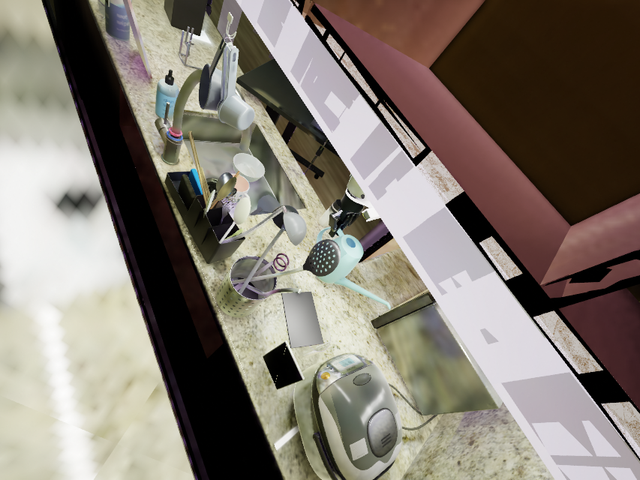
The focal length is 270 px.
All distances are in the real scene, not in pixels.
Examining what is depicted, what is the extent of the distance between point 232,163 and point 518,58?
1.111 meters

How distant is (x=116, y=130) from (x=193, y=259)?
882mm

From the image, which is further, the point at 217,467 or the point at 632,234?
the point at 217,467

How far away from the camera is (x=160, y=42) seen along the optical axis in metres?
1.191

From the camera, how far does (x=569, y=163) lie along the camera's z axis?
1.208 ft

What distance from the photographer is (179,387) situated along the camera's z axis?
1218 mm

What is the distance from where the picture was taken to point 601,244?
0.659 ft

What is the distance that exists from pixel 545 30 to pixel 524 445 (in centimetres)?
81.6

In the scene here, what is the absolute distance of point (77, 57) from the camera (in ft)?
5.012

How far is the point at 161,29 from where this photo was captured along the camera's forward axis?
1248 mm

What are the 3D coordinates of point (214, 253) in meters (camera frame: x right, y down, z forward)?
(-0.286, 0.036, 0.718)

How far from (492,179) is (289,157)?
1063mm

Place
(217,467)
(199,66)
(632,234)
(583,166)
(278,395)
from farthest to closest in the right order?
(199,66)
(217,467)
(278,395)
(583,166)
(632,234)

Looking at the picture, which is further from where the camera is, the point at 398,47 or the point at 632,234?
the point at 398,47

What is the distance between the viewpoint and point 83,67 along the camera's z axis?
1.506 m

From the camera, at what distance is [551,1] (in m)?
0.352

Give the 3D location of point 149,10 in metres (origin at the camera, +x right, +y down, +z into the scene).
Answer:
(-0.821, -1.104, 1.281)
